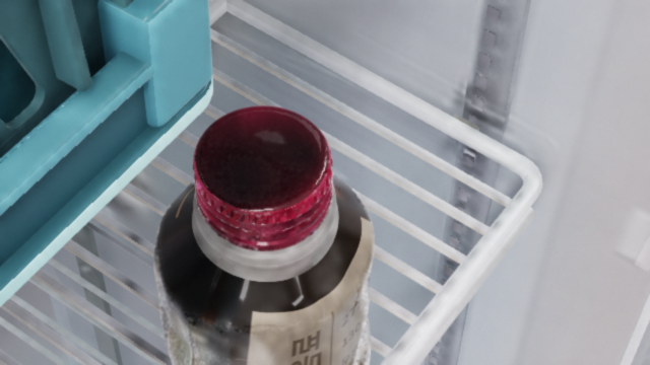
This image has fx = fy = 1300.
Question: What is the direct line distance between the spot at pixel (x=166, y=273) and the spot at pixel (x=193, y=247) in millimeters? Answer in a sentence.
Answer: The segment joining the spot at pixel (x=166, y=273) and the spot at pixel (x=193, y=247) has a length of 13 mm.

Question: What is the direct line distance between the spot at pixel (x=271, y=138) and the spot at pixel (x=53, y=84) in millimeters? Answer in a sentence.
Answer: The segment joining the spot at pixel (x=271, y=138) and the spot at pixel (x=53, y=84) has a length of 212 mm.

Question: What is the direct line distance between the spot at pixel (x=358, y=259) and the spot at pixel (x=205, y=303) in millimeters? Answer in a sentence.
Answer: The segment joining the spot at pixel (x=358, y=259) and the spot at pixel (x=205, y=303) has a length of 47 mm.

